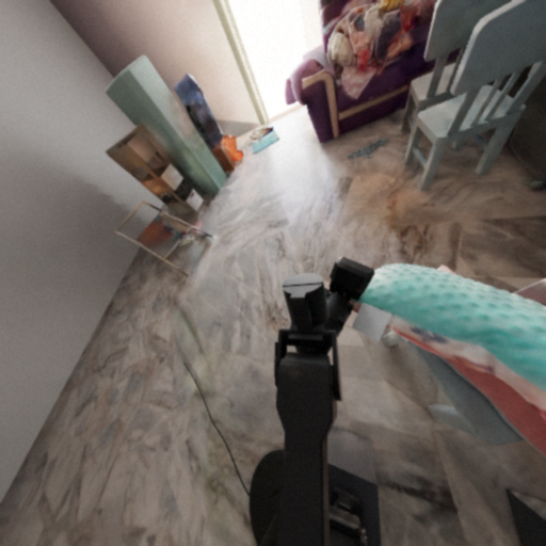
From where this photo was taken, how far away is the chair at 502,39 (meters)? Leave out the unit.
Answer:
0.539
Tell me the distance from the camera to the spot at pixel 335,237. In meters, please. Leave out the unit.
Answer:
1.143
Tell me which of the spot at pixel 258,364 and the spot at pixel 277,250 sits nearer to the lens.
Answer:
spot at pixel 258,364
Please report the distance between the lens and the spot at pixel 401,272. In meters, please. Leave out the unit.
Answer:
0.336
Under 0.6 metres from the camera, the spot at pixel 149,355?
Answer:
no
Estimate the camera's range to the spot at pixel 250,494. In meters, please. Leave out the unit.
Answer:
0.718
